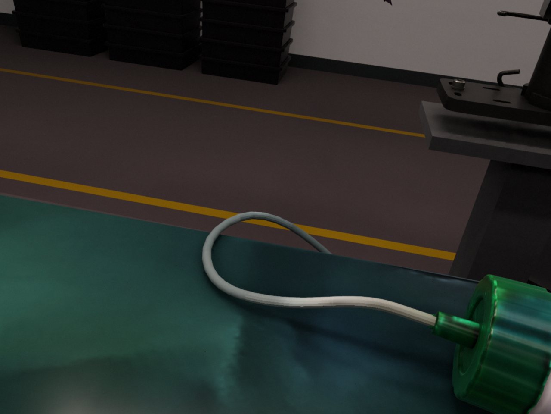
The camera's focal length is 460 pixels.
closer to camera: the surface at (542,222) or the surface at (347,399)? Answer in JSON. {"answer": "surface at (347,399)"}
which of the surface at (130,230) and the surface at (66,352) does the camera see from farther away
Answer in JSON. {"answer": "surface at (130,230)"}
Let me know the depth of the surface at (253,258). Give it in millimetres. Answer in JSON. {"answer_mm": 239}
Is the surface at (248,231) less than 900 millimetres away from where the picture was taken? Answer in JSON. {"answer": false}
the camera and the surface at (64,409) less than 70 millimetres apart? Answer in JSON. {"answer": false}
